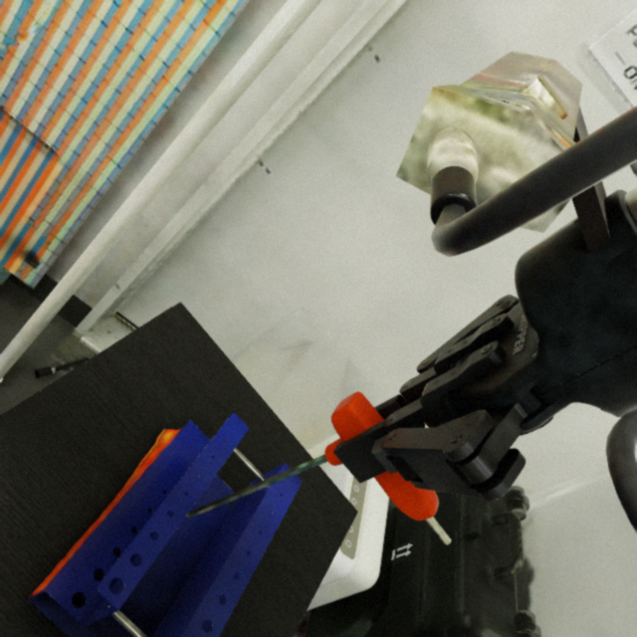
(1) The point at 194,386 is less than 3.4ft from camera, true?
Solution: yes
(2) How far apart, point to point, are the point at 297,612 and the point at 52,309? (Unit: feet)
Solution: 2.8ft
(3) I want to know how far the point at 364,515 is from the camera. (Unit: feet)
Solution: 4.8ft
(4) depth from camera for the point at 297,612
(Unit: feet)
Solution: 1.9ft
(5) what is distance between the point at 194,386 and the point at 372,484
(Unit: feet)
Solution: 3.5ft
(6) How far is the point at 52,309 from where the picture was taken? (Unit: feet)
Solution: 3.9ft
(7) Distance, the point at 364,515 to the point at 572,420? (Unit: feet)
Solution: 1.9ft
